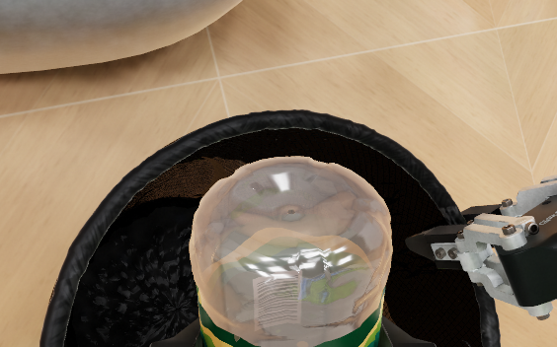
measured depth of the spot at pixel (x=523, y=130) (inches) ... 34.0
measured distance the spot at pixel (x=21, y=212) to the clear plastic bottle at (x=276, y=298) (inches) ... 21.2
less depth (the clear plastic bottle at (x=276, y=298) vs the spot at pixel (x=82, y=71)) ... clear plastic bottle at (x=276, y=298)
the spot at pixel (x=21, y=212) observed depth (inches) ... 24.6
